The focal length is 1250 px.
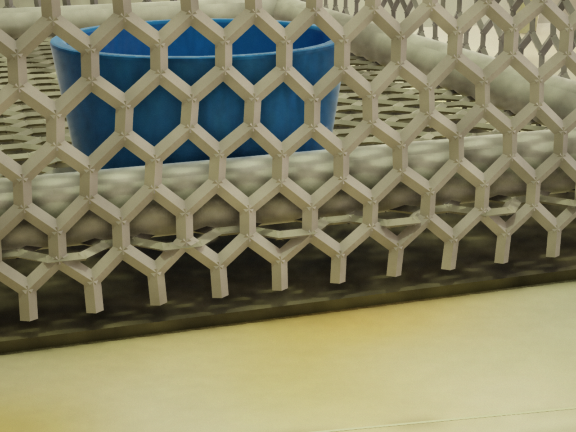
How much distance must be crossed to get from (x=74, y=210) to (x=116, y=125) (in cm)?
3.0

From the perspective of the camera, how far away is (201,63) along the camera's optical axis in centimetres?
43.3

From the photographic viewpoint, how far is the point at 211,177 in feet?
1.35

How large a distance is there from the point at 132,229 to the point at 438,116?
11.2 cm

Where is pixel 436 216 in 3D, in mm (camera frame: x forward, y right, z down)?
(444, 53, 0)

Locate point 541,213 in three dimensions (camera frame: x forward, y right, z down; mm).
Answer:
(456, 92, -1)

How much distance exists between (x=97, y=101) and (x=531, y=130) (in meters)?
0.23

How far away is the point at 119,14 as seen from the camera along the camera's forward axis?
38.4 centimetres

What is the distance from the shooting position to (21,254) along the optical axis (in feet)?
1.33

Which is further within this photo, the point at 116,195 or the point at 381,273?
the point at 381,273

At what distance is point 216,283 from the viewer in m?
0.42

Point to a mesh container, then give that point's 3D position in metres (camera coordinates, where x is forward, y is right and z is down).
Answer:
[334,238], at (0.511, 0.019, 0.009)

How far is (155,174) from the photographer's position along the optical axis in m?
0.40

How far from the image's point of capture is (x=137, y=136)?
39.8 centimetres

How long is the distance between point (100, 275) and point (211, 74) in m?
0.07

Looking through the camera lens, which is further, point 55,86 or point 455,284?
point 55,86

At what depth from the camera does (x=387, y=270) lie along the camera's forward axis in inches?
17.44

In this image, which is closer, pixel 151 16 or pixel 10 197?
pixel 10 197
